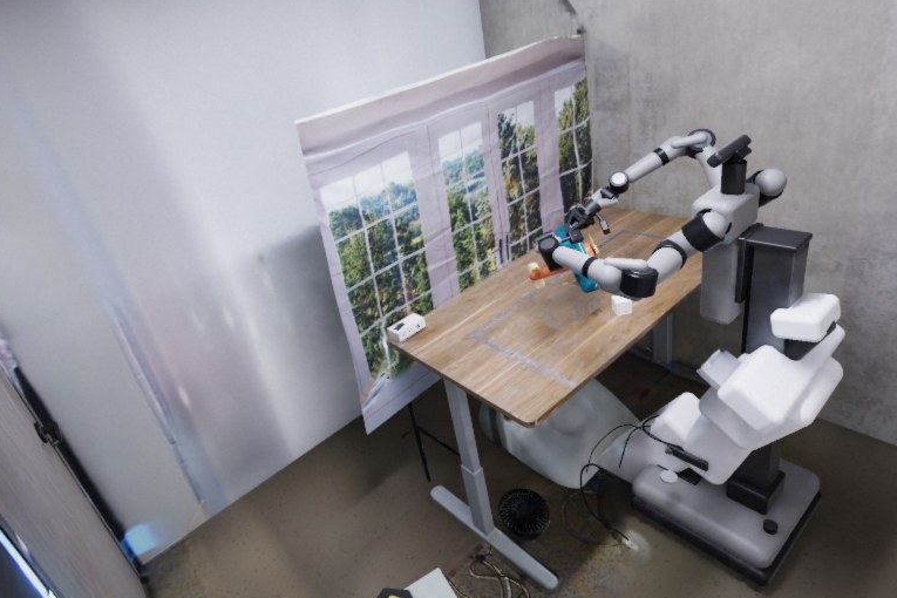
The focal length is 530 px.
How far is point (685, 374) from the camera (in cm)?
274.8
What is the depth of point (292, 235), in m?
2.550
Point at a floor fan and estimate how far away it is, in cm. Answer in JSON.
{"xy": [530, 507], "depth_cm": 219.2}
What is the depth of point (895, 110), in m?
1.756
